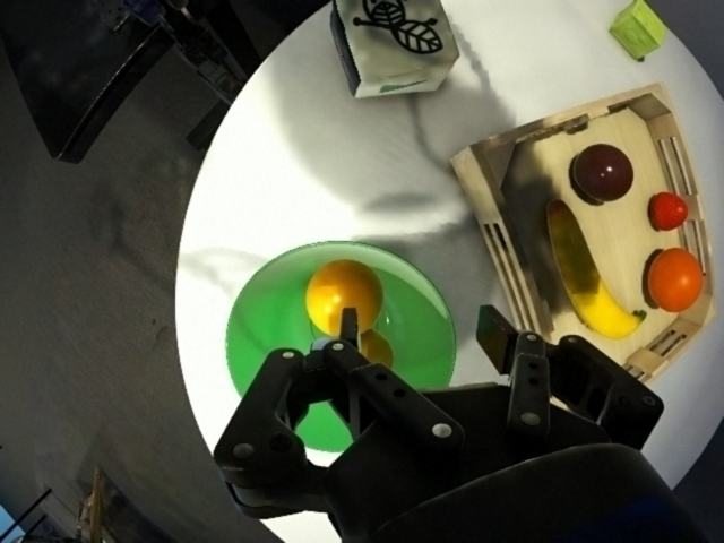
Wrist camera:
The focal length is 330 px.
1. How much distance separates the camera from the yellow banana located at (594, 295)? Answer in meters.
0.243
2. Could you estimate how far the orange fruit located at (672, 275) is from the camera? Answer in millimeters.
226
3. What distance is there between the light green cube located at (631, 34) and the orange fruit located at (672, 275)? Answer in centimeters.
29.2
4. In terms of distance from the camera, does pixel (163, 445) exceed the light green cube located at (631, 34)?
yes
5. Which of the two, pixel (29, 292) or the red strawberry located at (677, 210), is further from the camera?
pixel (29, 292)
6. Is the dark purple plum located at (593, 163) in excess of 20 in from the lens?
no
